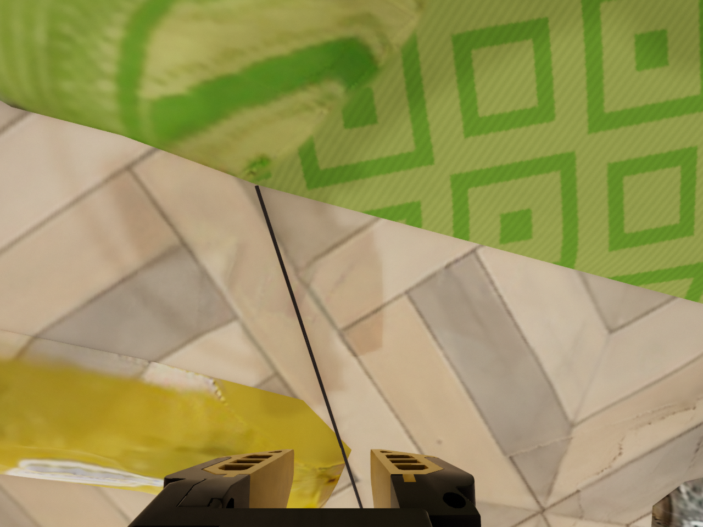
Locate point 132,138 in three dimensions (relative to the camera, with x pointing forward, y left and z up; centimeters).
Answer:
(17.5, 13.8, 7.9)

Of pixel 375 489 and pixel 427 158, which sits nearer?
pixel 375 489

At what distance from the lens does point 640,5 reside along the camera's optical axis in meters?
0.167

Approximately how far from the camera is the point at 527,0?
0.165 m

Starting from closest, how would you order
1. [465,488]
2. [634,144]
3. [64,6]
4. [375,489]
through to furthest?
[465,488] → [375,489] → [64,6] → [634,144]

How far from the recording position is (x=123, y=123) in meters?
0.172

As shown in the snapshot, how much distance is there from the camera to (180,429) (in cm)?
19.1

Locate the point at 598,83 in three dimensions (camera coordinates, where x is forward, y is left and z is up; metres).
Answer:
(0.173, -0.154, 0.112)

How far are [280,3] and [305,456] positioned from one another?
11.57 inches

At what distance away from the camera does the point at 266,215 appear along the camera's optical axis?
0.184m

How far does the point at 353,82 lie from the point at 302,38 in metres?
0.038

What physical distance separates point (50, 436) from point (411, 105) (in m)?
0.316

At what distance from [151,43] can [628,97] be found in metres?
0.291

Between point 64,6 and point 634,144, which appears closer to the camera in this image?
point 64,6

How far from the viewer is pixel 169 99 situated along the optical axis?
0.166 metres

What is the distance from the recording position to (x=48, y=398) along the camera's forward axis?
0.184 metres

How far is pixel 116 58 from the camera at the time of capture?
16.2 centimetres

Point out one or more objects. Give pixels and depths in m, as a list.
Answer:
- black spoke (267, 220): 0.184 m
